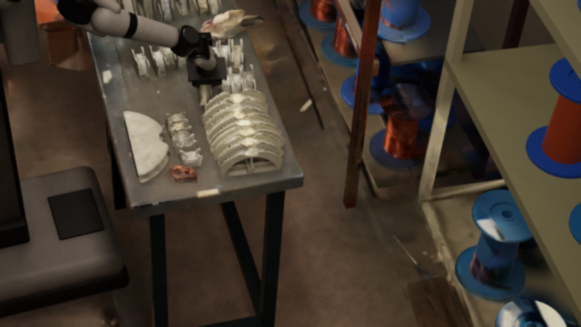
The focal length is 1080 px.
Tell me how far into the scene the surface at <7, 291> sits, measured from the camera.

About 340cm.

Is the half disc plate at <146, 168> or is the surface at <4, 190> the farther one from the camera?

It's the surface at <4, 190>.

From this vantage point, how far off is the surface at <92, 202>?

Depth: 364cm.

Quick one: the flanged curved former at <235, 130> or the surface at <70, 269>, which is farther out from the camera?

The surface at <70, 269> is further away.

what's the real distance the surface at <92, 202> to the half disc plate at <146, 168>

About 100cm, straight-line.

